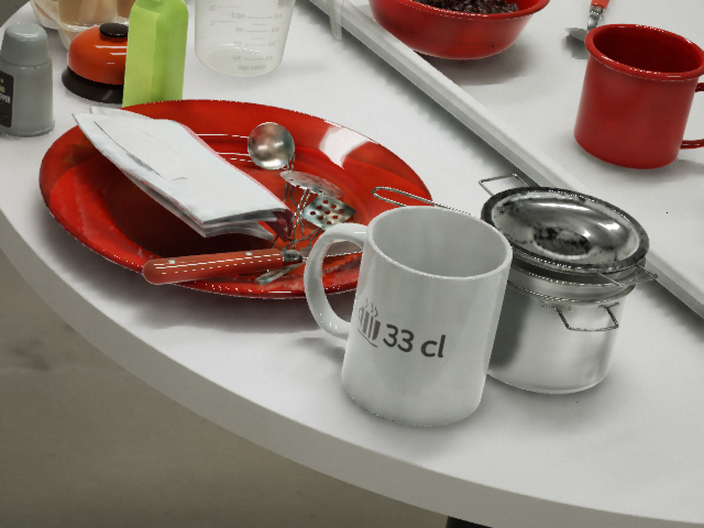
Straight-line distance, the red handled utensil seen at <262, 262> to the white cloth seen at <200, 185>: 7.8cm.
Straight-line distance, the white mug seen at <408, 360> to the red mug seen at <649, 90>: 38.7cm.
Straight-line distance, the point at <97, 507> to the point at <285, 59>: 81.9cm.
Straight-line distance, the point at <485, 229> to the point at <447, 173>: 26.6cm.
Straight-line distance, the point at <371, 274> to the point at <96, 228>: 21.0cm.
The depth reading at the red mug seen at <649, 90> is 125.6cm.
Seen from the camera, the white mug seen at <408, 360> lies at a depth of 96.3cm.
